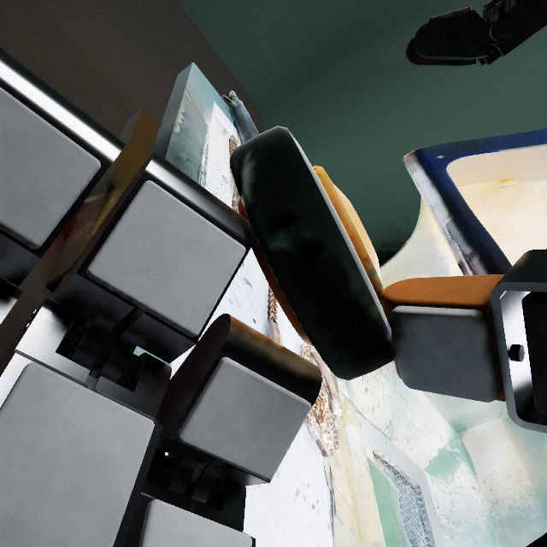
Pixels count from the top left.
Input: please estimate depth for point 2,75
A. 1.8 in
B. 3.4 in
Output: B. 3.4 in
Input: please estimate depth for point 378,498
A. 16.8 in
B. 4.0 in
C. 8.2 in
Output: A. 16.8 in
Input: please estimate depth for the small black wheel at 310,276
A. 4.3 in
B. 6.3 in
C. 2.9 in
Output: A. 4.3 in
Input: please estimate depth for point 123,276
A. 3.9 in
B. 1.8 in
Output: A. 3.9 in
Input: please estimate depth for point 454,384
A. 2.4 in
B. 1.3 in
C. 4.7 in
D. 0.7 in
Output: C. 4.7 in
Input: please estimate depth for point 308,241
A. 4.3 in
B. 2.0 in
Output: A. 4.3 in
